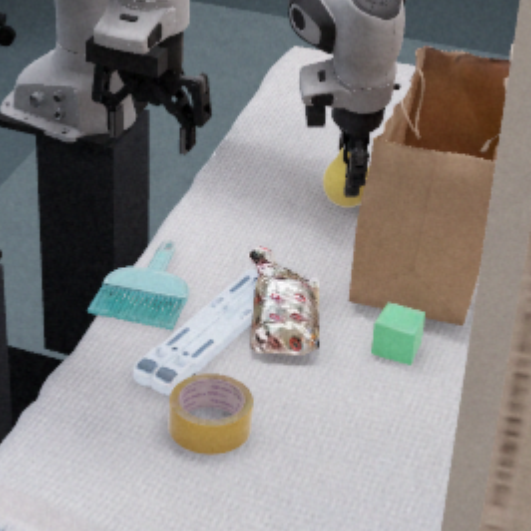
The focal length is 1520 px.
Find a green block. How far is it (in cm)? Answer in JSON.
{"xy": [406, 326], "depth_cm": 195.2}
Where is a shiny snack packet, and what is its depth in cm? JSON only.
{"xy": [276, 304], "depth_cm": 201.1}
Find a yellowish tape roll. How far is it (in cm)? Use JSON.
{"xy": [196, 434], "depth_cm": 180.5}
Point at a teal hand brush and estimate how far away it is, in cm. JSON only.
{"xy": [172, 288], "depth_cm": 208.9}
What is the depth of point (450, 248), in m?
1.965
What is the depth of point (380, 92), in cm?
209.3
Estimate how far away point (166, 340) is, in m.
1.981
